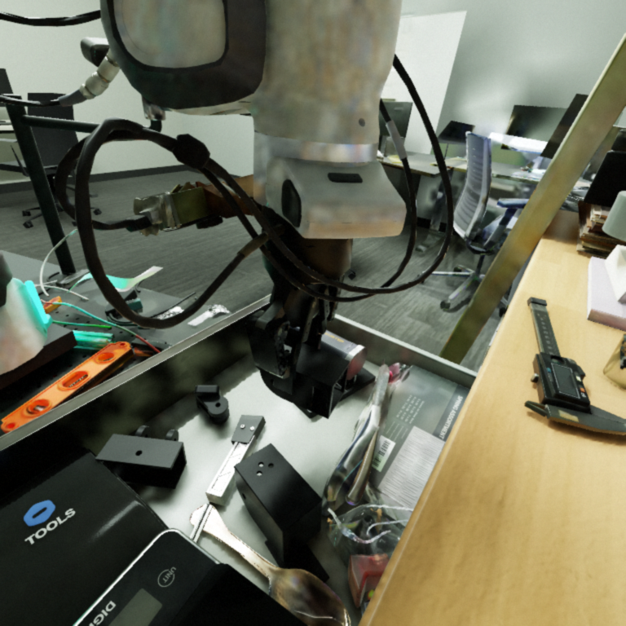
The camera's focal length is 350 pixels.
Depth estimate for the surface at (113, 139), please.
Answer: 15.4 cm.
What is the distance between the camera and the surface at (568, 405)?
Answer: 26.8 cm.
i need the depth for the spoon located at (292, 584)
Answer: 29.0 cm.
